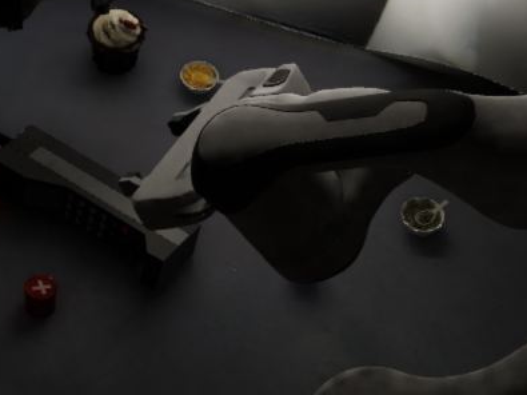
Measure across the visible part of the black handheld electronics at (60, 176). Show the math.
True size ≈ 7.2 cm
Opposite edges: (40, 212), (76, 150)
Size in the image = √((76 - 40)² + (212 - 150)²) = 72 px
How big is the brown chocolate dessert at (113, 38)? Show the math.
True size ≈ 7.4 cm
Opposite edges: (101, 73), (125, 9)
Size in the image = √((125 - 101)² + (73 - 9)²) = 68 px
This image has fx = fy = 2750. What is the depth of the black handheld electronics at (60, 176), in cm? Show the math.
Distance from the camera = focal length × true size / size in the image = 2750 × 7.2 / 72 = 275.0 cm
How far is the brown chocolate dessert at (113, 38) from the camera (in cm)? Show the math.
Distance from the camera = focal length × true size / size in the image = 2750 × 7.4 / 68 = 299.3 cm
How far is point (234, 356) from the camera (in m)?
2.618
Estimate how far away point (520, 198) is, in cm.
221.5
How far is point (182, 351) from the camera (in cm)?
262.0
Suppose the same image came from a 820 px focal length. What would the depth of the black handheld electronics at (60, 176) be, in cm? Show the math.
Distance from the camera = focal length × true size / size in the image = 820 × 7.2 / 72 = 82.0 cm
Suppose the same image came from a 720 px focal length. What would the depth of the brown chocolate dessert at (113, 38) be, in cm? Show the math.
Distance from the camera = focal length × true size / size in the image = 720 × 7.4 / 68 = 78.4 cm
